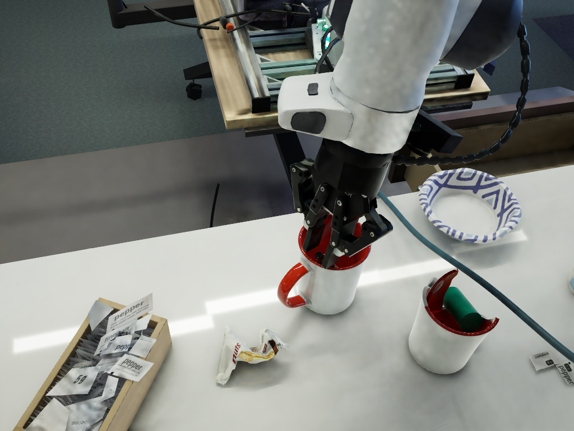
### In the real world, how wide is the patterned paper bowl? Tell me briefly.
It's about 5.7 in across.

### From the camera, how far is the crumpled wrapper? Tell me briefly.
It's about 27.4 in away.

